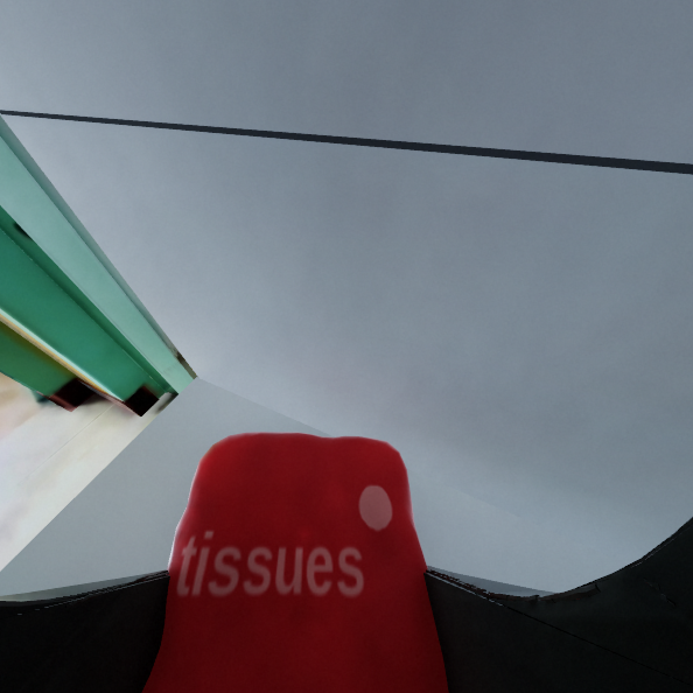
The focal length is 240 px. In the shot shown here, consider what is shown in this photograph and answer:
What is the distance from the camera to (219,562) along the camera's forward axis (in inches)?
1.97

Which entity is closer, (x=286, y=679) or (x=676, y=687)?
(x=676, y=687)

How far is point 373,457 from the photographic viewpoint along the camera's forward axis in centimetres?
7.3

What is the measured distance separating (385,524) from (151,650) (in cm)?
5.9

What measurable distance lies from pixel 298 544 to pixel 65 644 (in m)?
0.041

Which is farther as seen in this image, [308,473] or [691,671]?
[308,473]

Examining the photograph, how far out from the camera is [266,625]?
0.146 ft

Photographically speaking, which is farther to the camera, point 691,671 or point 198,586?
point 198,586

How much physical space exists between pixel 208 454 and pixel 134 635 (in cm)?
3.8

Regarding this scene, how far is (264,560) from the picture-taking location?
0.052 metres

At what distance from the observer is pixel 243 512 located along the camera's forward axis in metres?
0.058

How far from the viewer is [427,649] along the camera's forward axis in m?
0.041

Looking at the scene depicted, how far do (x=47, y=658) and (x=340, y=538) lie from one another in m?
0.051

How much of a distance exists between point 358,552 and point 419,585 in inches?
0.62

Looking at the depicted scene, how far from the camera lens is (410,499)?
7.0 centimetres

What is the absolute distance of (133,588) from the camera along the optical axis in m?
0.040

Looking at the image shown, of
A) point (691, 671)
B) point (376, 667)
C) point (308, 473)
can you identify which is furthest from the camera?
point (308, 473)

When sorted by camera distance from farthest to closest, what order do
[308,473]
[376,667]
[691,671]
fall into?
[308,473] → [376,667] → [691,671]

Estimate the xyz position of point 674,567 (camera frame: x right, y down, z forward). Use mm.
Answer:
(24, 18, 16)

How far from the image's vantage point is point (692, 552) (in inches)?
0.60

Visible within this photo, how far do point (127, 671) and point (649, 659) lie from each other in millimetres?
82

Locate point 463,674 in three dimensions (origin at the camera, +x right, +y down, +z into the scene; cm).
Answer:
(2.1, 6.4, 3.5)

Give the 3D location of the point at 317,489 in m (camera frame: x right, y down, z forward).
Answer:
(-0.009, 0.050, 0.062)
